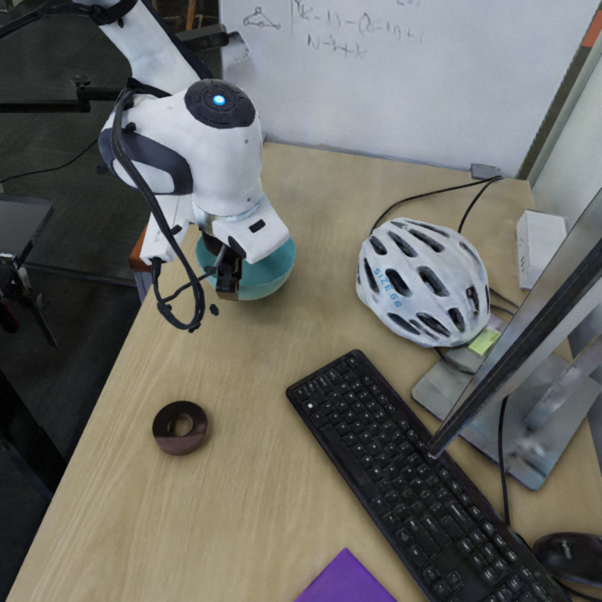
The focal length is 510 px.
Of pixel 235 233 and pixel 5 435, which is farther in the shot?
pixel 5 435

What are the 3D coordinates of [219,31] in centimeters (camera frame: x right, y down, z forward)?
(-15.6, -51.7, 97.6)

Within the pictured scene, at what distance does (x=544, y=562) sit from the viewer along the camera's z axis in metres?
0.625

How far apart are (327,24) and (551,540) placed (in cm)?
98.2

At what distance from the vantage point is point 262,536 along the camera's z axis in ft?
2.093

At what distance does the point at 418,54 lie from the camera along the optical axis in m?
1.051

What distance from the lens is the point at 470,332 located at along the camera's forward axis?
2.710ft

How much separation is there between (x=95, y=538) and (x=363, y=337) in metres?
0.483

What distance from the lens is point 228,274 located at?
0.705m

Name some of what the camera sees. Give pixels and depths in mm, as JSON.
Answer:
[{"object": "sticky note", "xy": [488, 334], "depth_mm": 862}, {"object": "black cable", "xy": [475, 199], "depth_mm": 906}, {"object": "white bike helmet", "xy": [397, 272], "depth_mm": 820}, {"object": "black keyboard", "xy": [447, 504], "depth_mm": 657}]

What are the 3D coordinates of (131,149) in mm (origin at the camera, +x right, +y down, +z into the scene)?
(-177, -158, 530)

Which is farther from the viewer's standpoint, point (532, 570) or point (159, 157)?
point (532, 570)

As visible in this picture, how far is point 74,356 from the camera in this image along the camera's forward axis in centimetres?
168.6

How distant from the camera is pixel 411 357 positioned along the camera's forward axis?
0.834m

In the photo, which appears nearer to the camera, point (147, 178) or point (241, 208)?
point (147, 178)

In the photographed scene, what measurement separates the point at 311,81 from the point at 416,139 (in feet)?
0.909

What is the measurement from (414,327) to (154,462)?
440 mm

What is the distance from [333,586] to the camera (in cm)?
60.4
